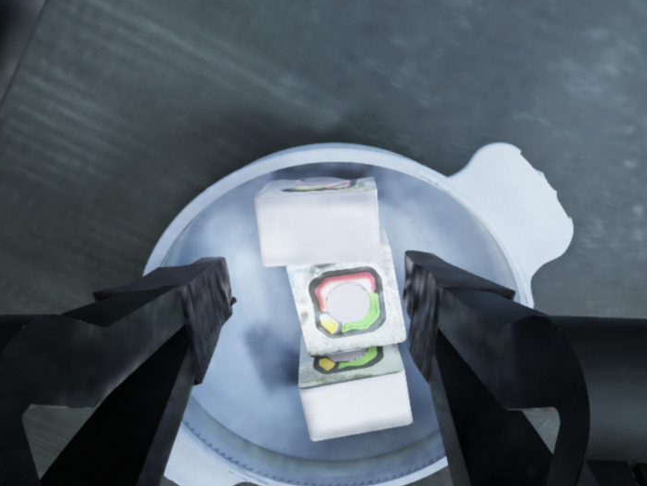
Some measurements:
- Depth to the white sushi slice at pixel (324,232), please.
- 14.4cm, roughly.
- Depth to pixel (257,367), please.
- 19.7cm, roughly.
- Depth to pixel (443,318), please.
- 9.8cm, roughly.
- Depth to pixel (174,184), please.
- 18.3cm, roughly.
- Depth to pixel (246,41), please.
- 16.6cm, roughly.
